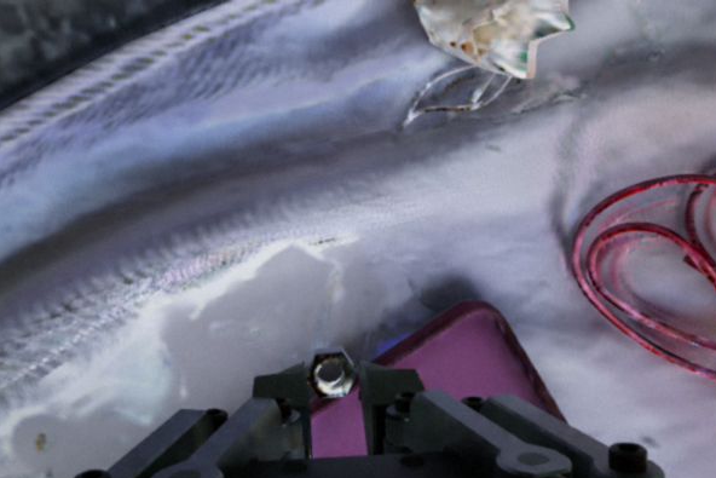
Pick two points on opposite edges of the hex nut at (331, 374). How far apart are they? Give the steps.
Actual size ≈ 1.4 cm
Opposite edges: (329, 347), (334, 396)
Size in the image = √((334 − 329)² + (396 − 347)²) = 49 px
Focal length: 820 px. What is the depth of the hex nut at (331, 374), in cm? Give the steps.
Distance = focal length × actual size ÷ size in the image = 820 × 1.4 ÷ 49 = 23.4 cm
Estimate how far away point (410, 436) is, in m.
0.160
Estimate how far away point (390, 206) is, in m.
0.271
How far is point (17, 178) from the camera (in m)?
0.254
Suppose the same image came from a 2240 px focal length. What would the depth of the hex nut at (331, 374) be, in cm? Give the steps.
Distance = focal length × actual size ÷ size in the image = 2240 × 1.4 ÷ 49 = 64.0 cm
